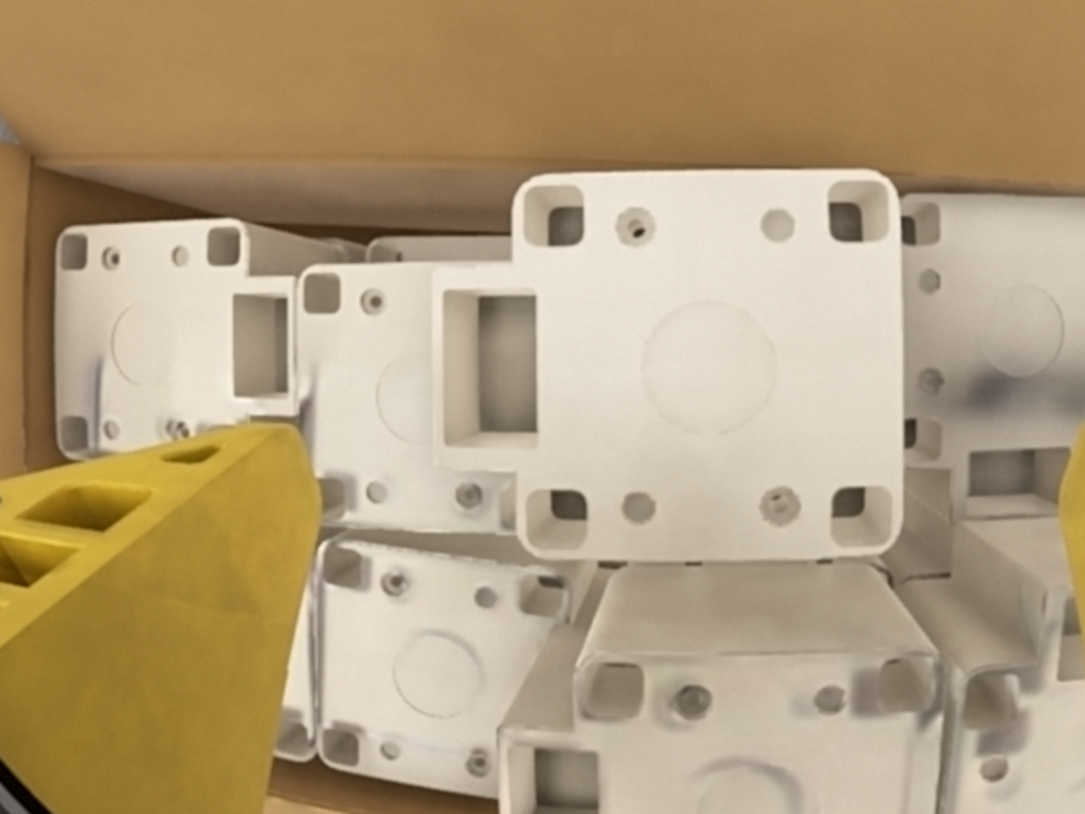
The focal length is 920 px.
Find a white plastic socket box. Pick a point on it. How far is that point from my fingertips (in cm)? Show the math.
Where the fingertips would meet: pixel (687, 471), depth ≈ 9.9 cm
White plastic socket box: pixel (657, 418), depth ≈ 14.1 cm
Forward = object depth - fingertip depth = 14.1 - 9.9 = 4.2 cm
Right of the fingertips ≈ -0.2 cm
Down from the fingertips ≈ 0.1 cm
Straight-line distance = sqrt(forward^2 + right^2 + down^2) = sqrt(4.2^2 + (-0.2)^2 + 0.1^2) = 4.2 cm
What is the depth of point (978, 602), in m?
0.170
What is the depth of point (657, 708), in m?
0.137
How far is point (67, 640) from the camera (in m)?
0.057
